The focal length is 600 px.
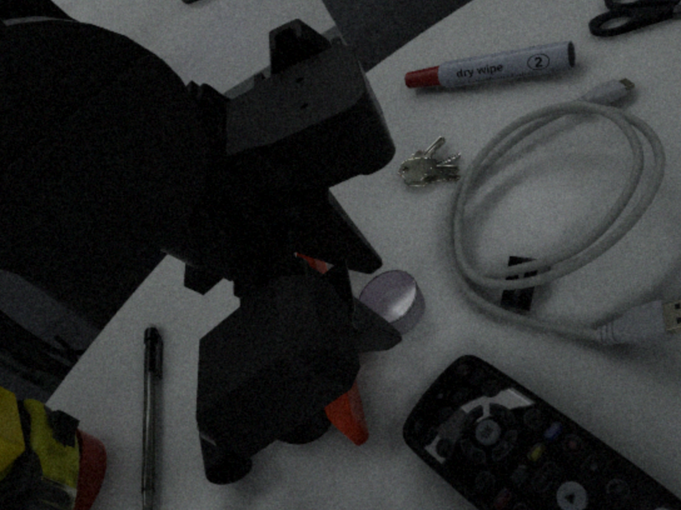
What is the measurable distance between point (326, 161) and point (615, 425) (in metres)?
0.16

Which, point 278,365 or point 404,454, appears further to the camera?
point 404,454

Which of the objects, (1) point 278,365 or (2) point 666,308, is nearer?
(1) point 278,365

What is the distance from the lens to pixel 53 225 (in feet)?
0.44

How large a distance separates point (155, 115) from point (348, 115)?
8.6cm

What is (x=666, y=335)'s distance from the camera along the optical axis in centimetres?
22.7

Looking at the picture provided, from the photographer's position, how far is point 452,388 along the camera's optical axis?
26.0 cm

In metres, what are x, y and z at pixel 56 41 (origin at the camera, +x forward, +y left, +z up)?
(0.125, 0.058, 0.044)

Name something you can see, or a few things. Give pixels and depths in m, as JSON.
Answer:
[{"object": "white cable coil", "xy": [604, 90], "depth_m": 0.337}, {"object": "black scissors", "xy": [672, 3], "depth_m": 0.361}, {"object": "white marker", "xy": [516, 65], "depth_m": 0.387}, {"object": "black handset", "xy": [532, 476], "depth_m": 0.218}]

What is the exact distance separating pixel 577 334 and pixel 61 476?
0.891ft

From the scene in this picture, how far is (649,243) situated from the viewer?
10.87 inches

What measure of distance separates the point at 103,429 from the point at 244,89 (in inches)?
12.31

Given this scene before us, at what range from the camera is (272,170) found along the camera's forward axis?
0.22 m

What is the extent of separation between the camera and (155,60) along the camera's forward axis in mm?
133

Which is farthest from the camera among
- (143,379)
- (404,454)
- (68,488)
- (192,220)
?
(143,379)

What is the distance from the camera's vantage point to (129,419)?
1.263 feet

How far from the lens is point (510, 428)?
0.23 meters

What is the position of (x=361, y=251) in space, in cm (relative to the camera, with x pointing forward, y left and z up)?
(32.7, -1.2, 0.2)
